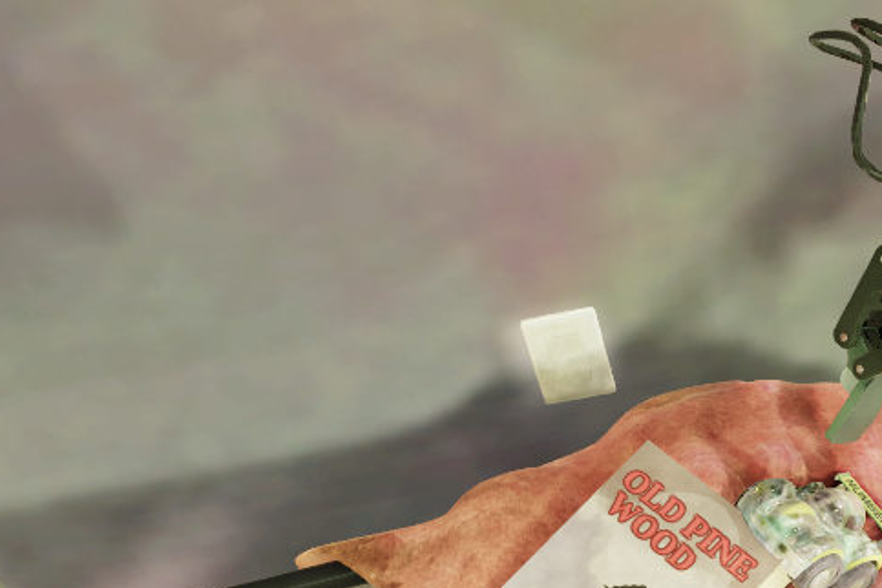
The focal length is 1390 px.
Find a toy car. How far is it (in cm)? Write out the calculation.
Position in the image: (828, 523)
Endpoints: (778, 478), (870, 586)
Apparent size = √((870 − 778)² + (586 − 478)²) = 142 px
True size ≈ 7.8 cm
Depth = focal length × true size ÷ apparent size = 1390 × 7.8 ÷ 142 = 76.4 cm
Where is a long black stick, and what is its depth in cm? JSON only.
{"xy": [278, 585], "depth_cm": 83.0}
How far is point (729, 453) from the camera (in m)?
0.79
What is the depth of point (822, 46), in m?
0.77
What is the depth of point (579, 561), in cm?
72.8
